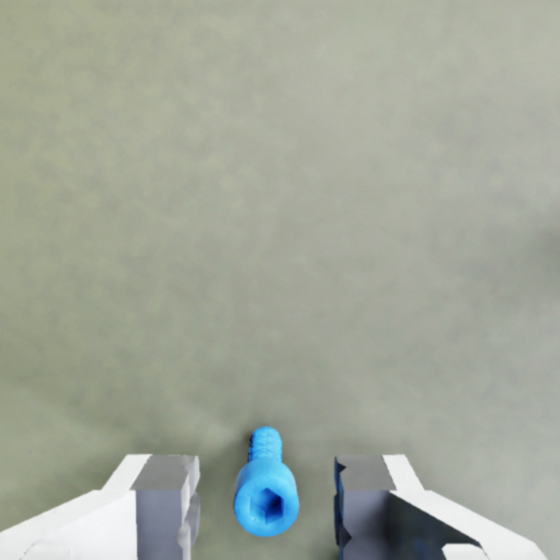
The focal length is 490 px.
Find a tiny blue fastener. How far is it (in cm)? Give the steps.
Pixel: (262, 484)
Edge pixels: (236, 481), (294, 481)
Span in pixels = 294 − 236 = 58 px
True span ≈ 1.1 cm
Distance from the camera = focal length × true span / span in pixels = 490 × 1.1 / 58 = 9.3 cm
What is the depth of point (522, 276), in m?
0.118
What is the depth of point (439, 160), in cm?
11.6
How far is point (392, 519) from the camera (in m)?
0.086
